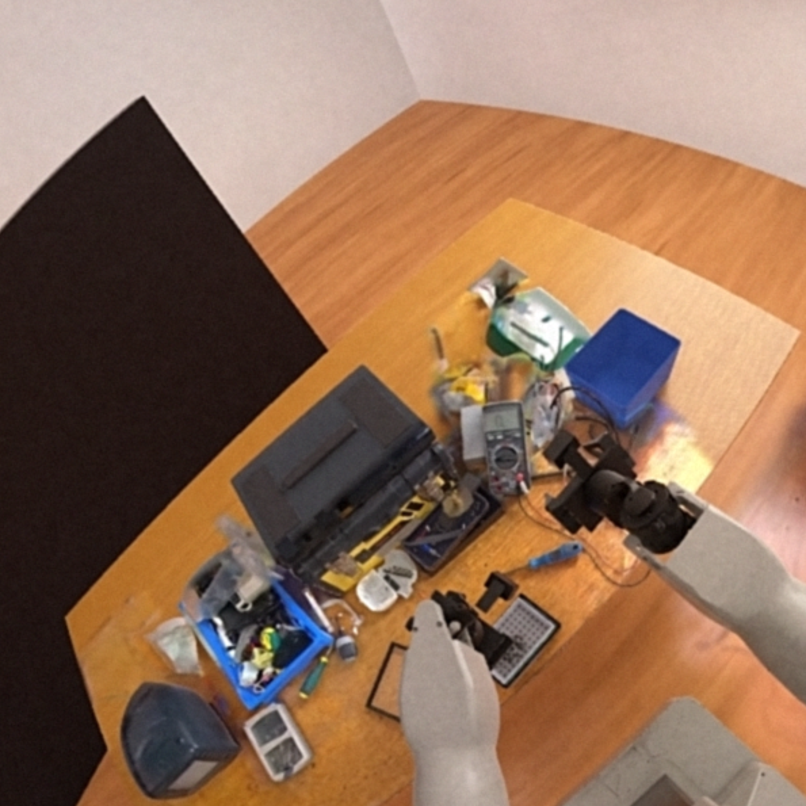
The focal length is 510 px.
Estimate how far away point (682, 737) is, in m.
0.98
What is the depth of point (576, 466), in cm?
61.0
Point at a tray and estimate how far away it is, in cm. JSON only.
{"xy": [434, 561], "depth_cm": 92.9}
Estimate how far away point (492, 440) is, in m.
0.95
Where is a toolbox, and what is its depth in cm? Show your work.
Pixel: (369, 472)
Edge pixels: (269, 551), (421, 419)
Size in the image = sqrt((421 - 269)^2 + (551 - 419)^2) = 201 px
Real size ≈ 35.0 cm
Distance from the camera = focal length * real size / size in the image = 510 * 35.0 / 201 = 88.8 cm
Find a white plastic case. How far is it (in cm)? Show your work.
Pixel: (382, 600)
Edge pixels: (367, 605), (411, 560)
Size in the image = sqrt((411 - 367)^2 + (605 - 560)^2) = 63 px
Real size ≈ 12.6 cm
Distance from the camera = focal length * real size / size in the image = 510 * 12.6 / 63 = 102.0 cm
